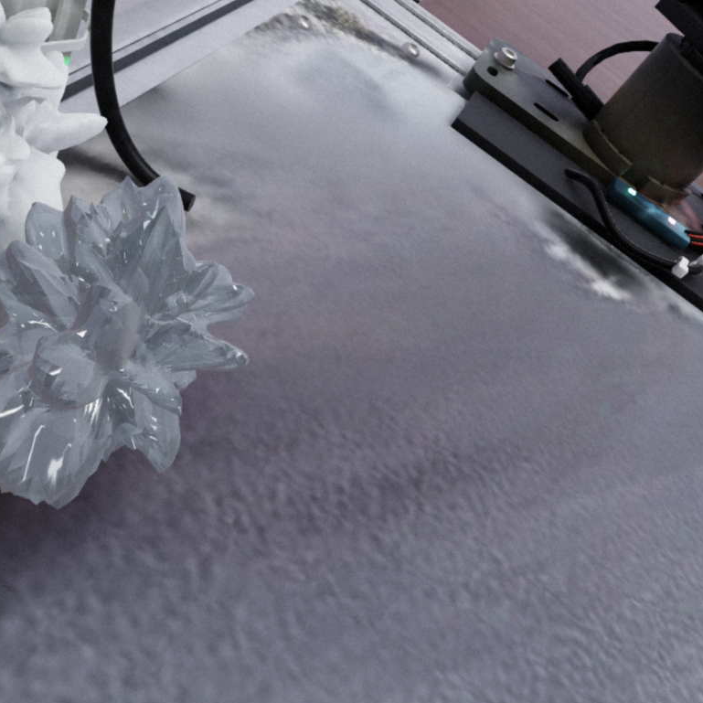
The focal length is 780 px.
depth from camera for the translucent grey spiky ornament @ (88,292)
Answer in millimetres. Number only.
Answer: 131
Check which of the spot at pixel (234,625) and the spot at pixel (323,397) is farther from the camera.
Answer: spot at pixel (323,397)
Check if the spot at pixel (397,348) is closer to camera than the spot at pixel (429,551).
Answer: no
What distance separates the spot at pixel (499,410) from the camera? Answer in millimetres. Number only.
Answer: 264
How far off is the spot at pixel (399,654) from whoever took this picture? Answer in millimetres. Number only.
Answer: 190
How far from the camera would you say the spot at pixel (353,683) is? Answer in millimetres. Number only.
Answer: 180
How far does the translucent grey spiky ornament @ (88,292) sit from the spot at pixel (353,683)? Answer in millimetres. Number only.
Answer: 108
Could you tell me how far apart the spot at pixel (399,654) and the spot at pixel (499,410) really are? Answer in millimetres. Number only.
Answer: 98
